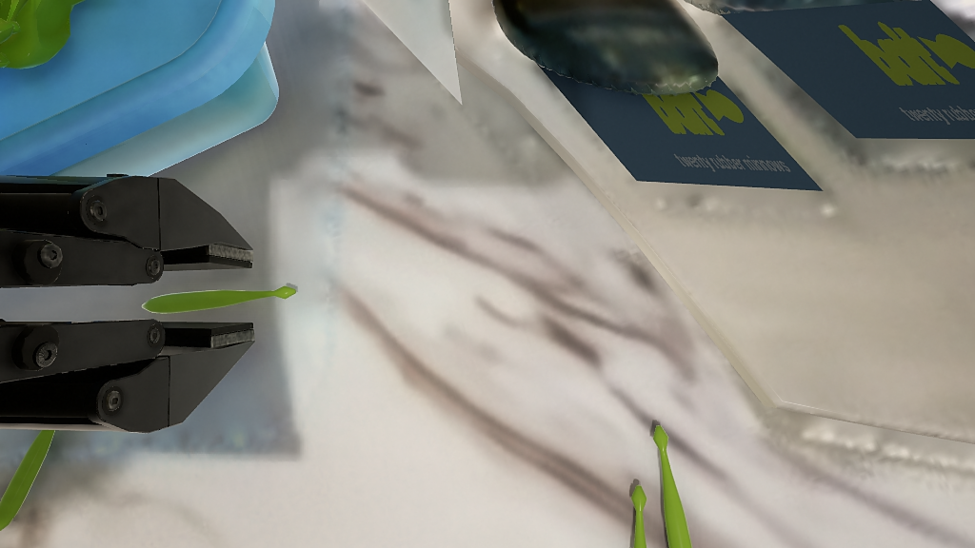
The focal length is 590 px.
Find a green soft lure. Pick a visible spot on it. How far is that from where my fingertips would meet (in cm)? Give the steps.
Where the fingertips would meet: pixel (206, 297), depth ≈ 16.4 cm
Green soft lure: pixel (186, 301), depth ≈ 16.8 cm
Forward = object depth − fingertip depth = 16.8 − 16.4 = 0.4 cm
Right of the fingertips ≈ -0.8 cm
Down from the fingertips ≈ 0.1 cm
Distance = √(forward² + right² + down²) = √(0.4² + (-0.8)² + 0.1²) = 0.9 cm
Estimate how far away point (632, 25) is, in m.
0.149
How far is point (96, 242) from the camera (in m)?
0.101
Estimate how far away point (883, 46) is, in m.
0.146
